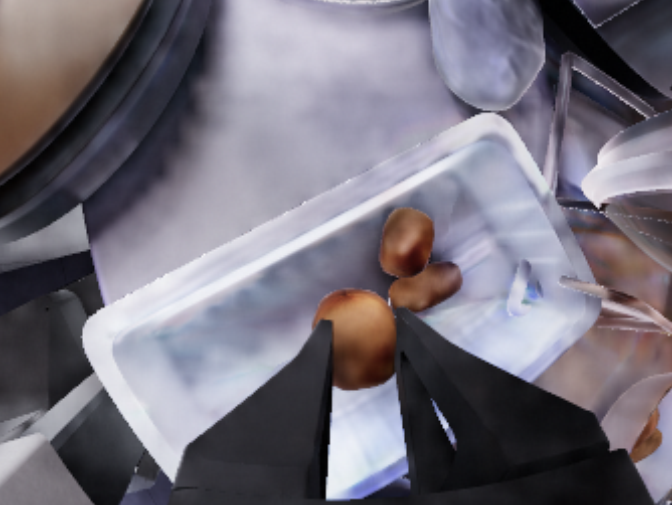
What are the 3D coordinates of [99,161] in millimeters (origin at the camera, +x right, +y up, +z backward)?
(-112, 39, -155)

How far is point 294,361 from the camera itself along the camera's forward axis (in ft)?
0.28

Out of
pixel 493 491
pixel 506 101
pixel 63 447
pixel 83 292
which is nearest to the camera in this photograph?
pixel 493 491

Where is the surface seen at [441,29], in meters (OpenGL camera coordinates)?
(0.059, 0.120, -0.181)

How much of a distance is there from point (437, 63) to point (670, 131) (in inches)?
5.82

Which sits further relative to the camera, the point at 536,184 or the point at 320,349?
the point at 536,184

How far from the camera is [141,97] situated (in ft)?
0.50

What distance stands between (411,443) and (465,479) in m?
0.04

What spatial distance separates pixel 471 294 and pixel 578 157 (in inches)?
4.82

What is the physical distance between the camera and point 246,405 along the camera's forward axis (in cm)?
6.4

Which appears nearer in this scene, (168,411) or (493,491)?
(493,491)

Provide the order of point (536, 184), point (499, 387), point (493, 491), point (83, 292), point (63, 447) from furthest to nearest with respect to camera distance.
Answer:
point (83, 292) > point (63, 447) > point (536, 184) > point (499, 387) > point (493, 491)

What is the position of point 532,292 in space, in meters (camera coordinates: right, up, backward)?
(0.115, -0.026, -0.208)

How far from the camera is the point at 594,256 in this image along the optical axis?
0.23 metres

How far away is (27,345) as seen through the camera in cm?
59.4

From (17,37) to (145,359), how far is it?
0.16m

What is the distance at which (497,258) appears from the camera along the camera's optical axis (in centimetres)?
20.9

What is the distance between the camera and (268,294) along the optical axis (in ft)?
0.61

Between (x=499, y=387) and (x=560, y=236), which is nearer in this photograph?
(x=499, y=387)

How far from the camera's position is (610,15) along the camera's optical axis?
13.1 cm

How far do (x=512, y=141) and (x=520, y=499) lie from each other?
0.513 ft

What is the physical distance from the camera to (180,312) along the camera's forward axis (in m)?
0.18

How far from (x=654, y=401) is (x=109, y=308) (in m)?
0.31
